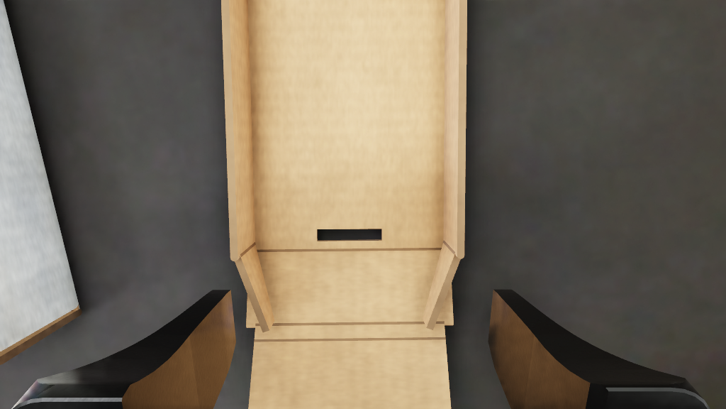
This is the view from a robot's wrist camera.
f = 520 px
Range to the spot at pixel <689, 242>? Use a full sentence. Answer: In this image, the depth of the spot at pixel <689, 242> is roughly 206 mm.
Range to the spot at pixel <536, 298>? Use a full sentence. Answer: In this image, the depth of the spot at pixel <536, 298> is roughly 208 mm.
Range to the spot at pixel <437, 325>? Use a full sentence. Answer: In this image, the depth of the spot at pixel <437, 325> is roughly 195 mm.
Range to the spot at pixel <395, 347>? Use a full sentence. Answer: In this image, the depth of the spot at pixel <395, 347> is roughly 191 mm.
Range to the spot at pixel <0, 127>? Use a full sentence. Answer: In this image, the depth of the spot at pixel <0, 127> is roughly 178 mm.
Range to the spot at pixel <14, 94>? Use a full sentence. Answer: In this image, the depth of the spot at pixel <14, 94> is roughly 189 mm.
